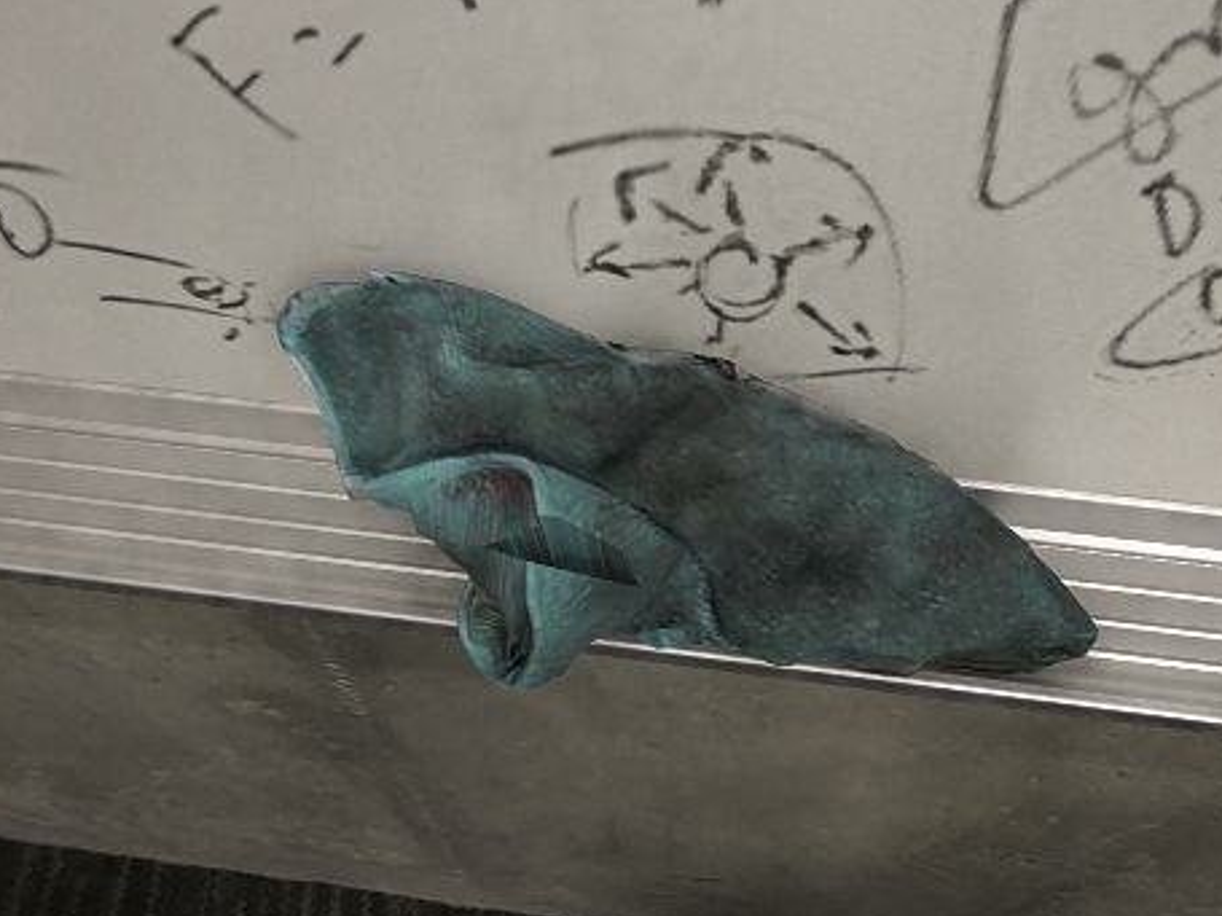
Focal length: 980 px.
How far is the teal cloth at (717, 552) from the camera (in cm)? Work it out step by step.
Actual size ≈ 24.8 cm
Endpoints: (328, 442), (1084, 657)
Size in pixels = √((1084 − 328)² + (657 − 442)²) = 786 px
Distance from the camera = focal length × actual size ÷ size in pixels = 980 × 24.8 ÷ 786 = 30.9 cm
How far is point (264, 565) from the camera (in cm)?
34.7
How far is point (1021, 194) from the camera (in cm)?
25.2
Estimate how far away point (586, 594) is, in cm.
26.1
